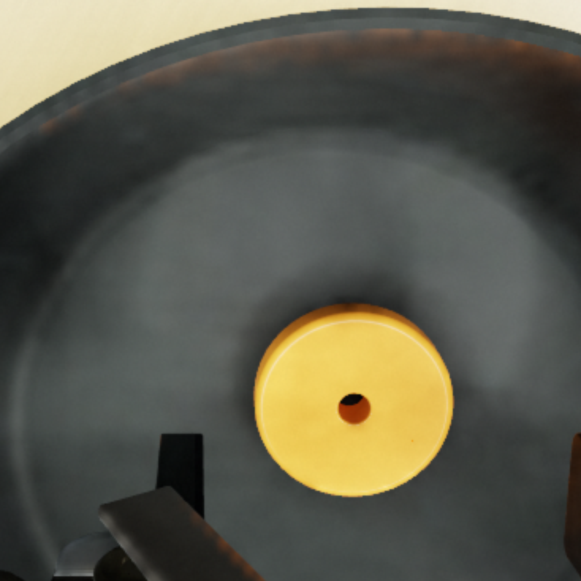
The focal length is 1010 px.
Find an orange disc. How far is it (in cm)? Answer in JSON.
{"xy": [363, 463], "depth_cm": 19.7}
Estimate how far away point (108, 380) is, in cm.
20.5
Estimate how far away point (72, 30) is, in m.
0.193
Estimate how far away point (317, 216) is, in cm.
19.4
